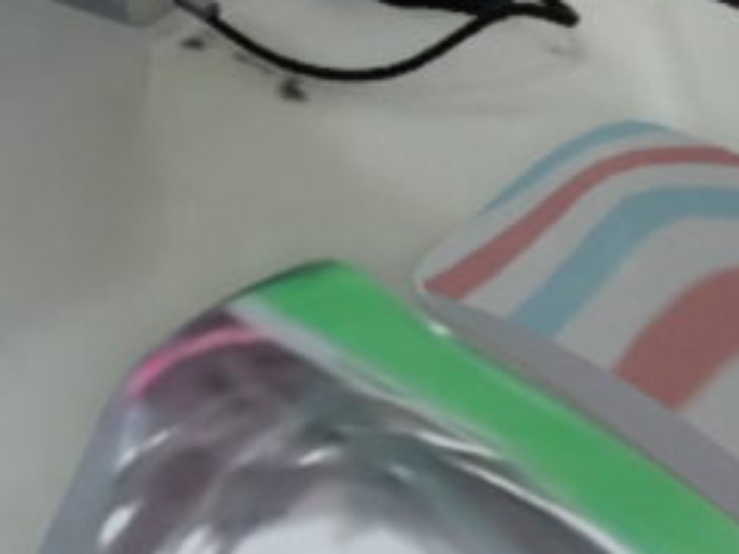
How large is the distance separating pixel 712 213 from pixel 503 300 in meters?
0.053

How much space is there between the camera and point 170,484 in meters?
0.116

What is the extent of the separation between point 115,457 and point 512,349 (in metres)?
0.096

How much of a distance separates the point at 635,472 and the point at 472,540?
5.1 cm

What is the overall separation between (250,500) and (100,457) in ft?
0.127

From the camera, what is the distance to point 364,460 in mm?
109

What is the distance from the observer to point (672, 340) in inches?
6.20

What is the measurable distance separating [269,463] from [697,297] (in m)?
0.100

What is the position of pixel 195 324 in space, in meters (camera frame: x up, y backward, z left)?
(-0.012, -0.159, 0.043)

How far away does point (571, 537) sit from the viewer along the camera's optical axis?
0.108 metres

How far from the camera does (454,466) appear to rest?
113mm

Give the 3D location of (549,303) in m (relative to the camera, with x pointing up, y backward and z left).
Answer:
(-0.006, -0.169, -0.037)

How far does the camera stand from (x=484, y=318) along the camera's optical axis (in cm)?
17.3

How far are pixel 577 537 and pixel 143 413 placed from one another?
7.9 centimetres

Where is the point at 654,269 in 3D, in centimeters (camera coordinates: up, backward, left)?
(0.2, -16.9, -5.8)

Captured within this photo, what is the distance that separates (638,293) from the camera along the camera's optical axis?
165mm

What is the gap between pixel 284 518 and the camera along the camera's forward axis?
0.101m

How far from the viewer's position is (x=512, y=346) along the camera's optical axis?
173 mm
